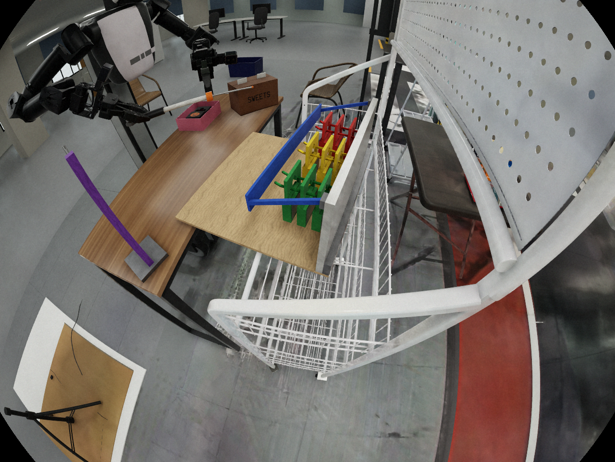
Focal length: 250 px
> Give the depth of the folding table at pixel [437, 173] relative to the camera.
995mm
> Which one's nearer, the black stand at pixel [91, 404] or the white rack at pixel [398, 151]?
the black stand
> depth of the board at pixel [258, 226]
536mm
> Depth-wise, which is further back, pixel [466, 110] or pixel [178, 351]?
pixel [178, 351]
> Tell me the depth offset from pixel [468, 298] to pixel [241, 217].
408mm
> I'd like the distance from the camera to pixel [231, 459].
820mm
> Need depth of pixel [214, 369] from the camera.
1115mm
